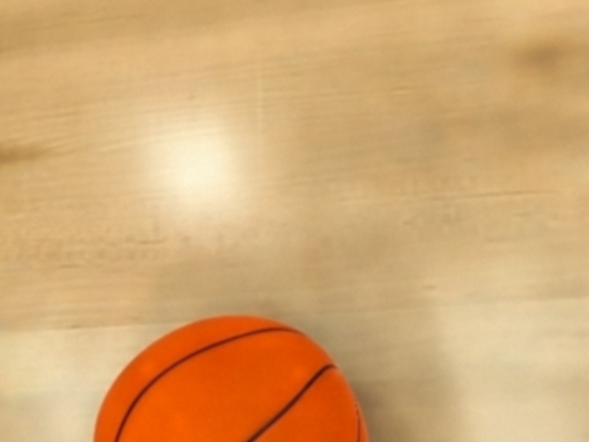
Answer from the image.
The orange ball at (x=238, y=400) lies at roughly 22.4 centimetres from the camera.
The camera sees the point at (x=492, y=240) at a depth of 29.9 centimetres.
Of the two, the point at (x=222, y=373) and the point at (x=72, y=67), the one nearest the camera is the point at (x=222, y=373).
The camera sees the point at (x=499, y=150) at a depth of 30.9 centimetres.
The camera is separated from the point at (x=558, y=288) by 28.8 centimetres.
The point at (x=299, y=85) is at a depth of 33.9 centimetres.
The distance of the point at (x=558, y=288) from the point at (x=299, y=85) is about 13.4 centimetres.
